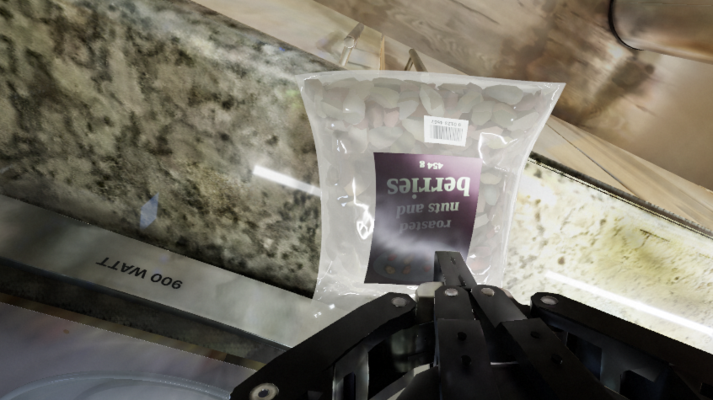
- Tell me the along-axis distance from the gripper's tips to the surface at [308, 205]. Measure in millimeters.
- Estimated 118 millimeters.
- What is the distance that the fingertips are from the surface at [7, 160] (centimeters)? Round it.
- roughly 31 centimeters
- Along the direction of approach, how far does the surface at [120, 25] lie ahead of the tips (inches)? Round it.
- It's 3 inches.
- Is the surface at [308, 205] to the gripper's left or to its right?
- Hmm, left.
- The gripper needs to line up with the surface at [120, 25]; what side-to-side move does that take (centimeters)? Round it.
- 18 centimeters to the left or so.
